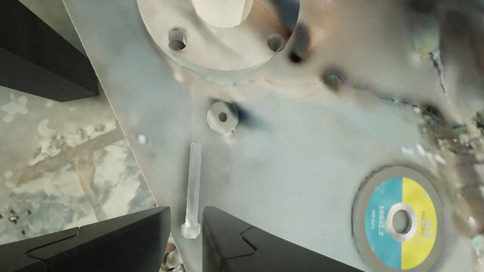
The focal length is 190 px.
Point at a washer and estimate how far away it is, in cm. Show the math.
Position in the image: (218, 127)
Endpoints: (206, 117), (238, 117)
Apparent size = 238 - 206 = 32 px
Physical size: about 1.9 cm
Distance = focal length * physical size / apparent size = 190 * 1.9 / 32 = 11.3 cm
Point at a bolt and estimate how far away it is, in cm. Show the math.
Position in the image: (194, 168)
Endpoints: (190, 238), (192, 142)
Apparent size = sqrt((192 - 190)^2 + (238 - 142)^2) = 96 px
Physical size: about 4.8 cm
Distance = focal length * physical size / apparent size = 190 * 4.8 / 96 = 9.5 cm
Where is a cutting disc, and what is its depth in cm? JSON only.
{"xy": [395, 191], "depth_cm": 12.8}
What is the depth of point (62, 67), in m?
0.543
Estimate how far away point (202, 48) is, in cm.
10.5
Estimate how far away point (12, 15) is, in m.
0.397
